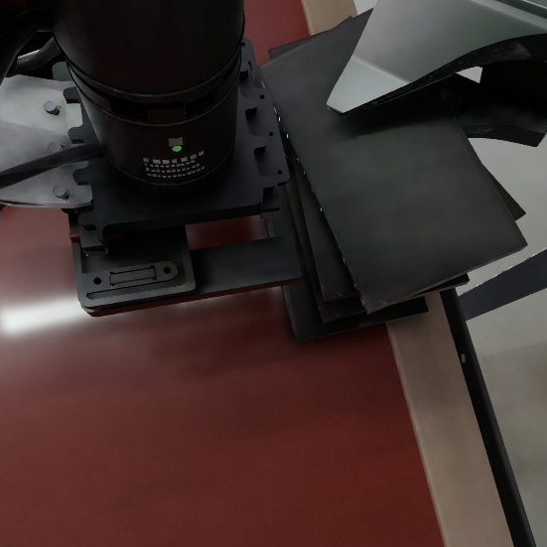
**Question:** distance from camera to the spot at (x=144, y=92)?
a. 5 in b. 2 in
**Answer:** a. 5 in

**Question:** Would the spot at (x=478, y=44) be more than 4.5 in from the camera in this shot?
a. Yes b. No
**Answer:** a. Yes

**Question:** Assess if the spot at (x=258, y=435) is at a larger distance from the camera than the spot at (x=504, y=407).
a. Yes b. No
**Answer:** b. No

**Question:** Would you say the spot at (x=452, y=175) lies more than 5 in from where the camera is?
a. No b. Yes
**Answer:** b. Yes

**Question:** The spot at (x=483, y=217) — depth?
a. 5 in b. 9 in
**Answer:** b. 9 in

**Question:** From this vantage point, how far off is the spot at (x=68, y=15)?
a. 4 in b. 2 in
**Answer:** a. 4 in

